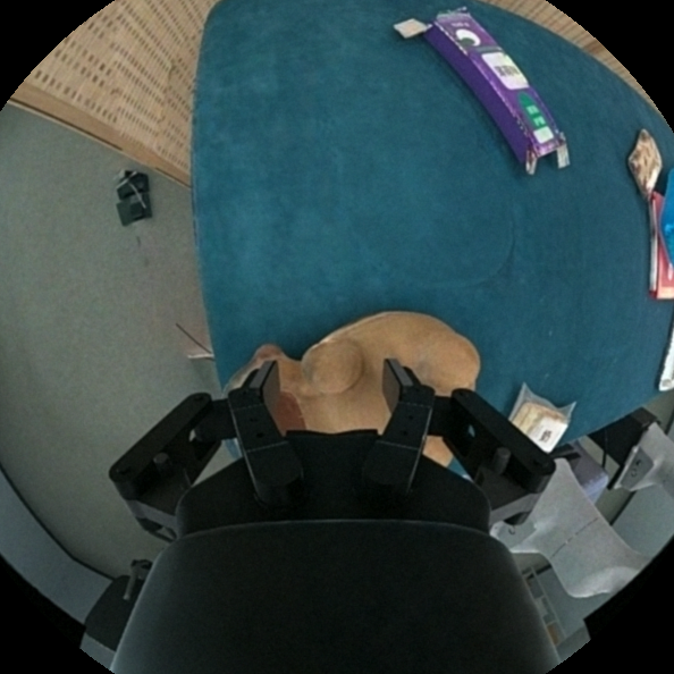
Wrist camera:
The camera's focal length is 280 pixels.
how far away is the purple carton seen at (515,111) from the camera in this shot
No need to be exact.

Approx. 17 cm.

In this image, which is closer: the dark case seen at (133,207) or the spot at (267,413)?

The spot at (267,413).

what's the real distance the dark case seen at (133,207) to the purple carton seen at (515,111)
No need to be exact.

Approx. 124 cm.

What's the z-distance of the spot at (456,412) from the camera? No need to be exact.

Approx. 10 cm.

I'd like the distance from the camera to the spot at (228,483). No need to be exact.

Approx. 6 cm.

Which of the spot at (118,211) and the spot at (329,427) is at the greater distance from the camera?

The spot at (118,211).

